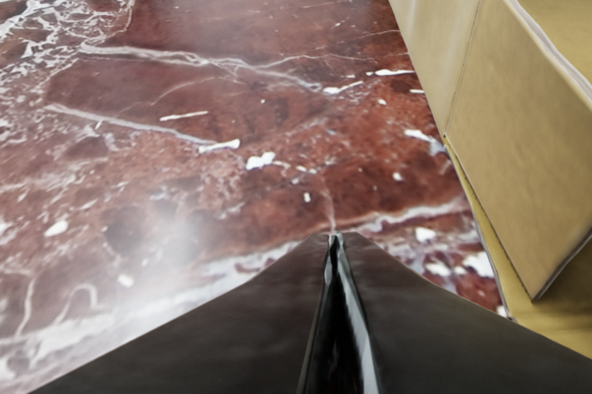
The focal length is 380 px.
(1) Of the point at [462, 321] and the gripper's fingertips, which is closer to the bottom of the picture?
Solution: The point at [462, 321] is closer to the bottom edge than the gripper's fingertips.
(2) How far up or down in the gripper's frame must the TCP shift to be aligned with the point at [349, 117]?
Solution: Shift 1.6 cm up.
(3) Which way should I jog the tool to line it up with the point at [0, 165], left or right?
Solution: That's left.
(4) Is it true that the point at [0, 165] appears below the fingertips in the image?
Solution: No.
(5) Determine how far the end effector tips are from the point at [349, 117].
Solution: I'd put it at 6.4 cm.
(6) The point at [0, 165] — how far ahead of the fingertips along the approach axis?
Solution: 4.5 cm from the fingertips.
